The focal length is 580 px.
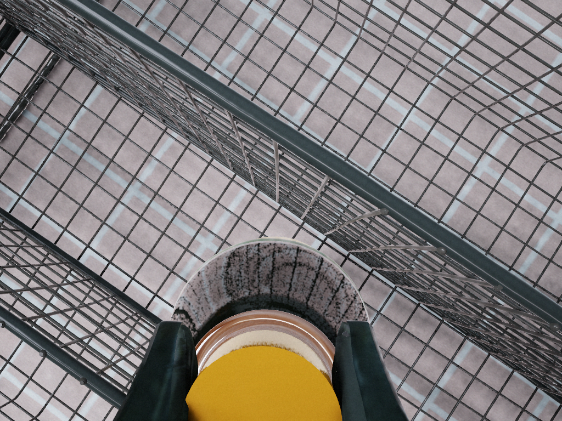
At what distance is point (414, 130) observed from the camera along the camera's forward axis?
0.305m

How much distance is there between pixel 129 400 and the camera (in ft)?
0.294

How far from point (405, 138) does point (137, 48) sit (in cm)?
21.7

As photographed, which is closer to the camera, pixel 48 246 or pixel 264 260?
pixel 264 260

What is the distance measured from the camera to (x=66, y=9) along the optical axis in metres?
0.130

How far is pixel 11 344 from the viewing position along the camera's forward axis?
30.3 centimetres

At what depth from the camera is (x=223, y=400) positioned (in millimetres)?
90

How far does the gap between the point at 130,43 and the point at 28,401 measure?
0.838 feet

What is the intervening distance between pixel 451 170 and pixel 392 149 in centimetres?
3.3

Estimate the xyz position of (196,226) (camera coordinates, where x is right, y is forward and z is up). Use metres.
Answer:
(-0.045, 0.305, -0.008)

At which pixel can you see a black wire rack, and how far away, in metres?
(109, 28), 0.109 metres

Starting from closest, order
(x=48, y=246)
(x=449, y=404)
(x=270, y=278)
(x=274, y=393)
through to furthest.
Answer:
1. (x=274, y=393)
2. (x=270, y=278)
3. (x=48, y=246)
4. (x=449, y=404)

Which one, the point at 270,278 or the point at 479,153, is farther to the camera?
the point at 479,153

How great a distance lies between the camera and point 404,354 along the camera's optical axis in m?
0.300

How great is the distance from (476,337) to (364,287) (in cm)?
7.2

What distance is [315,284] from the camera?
134 millimetres

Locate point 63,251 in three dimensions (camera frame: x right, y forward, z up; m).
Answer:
(-0.097, 0.258, -0.018)

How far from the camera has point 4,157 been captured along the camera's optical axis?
307 mm
